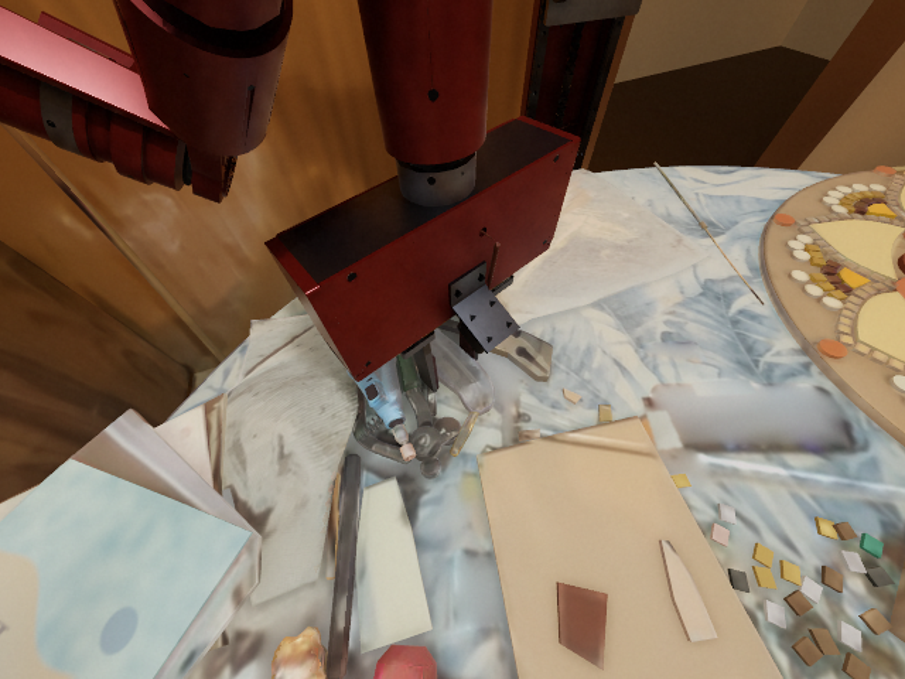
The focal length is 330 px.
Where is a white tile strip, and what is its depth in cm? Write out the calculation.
Location: (388, 549)
Opposite edges: (356, 569), (416, 557)
Apparent size = sqrt((416 - 356)**2 + (569 - 557)**2) = 61 px
Physical size ~ 4.2 cm
Depth = focal length * physical size / apparent size = 330 * 4.2 / 61 = 22.7 cm
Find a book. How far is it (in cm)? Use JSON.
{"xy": [133, 446], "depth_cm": 24.5}
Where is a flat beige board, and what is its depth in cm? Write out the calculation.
Location: (601, 521)
Opposite edges: (500, 586), (709, 547)
Apparent size = sqrt((709 - 500)**2 + (586 - 547)**2) = 213 px
Physical size ~ 14.0 cm
Depth = focal length * physical size / apparent size = 330 * 14.0 / 213 = 21.7 cm
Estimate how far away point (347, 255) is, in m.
0.133
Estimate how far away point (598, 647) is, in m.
0.189
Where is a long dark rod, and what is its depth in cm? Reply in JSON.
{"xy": [341, 575], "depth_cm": 21.6}
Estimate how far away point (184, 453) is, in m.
0.244
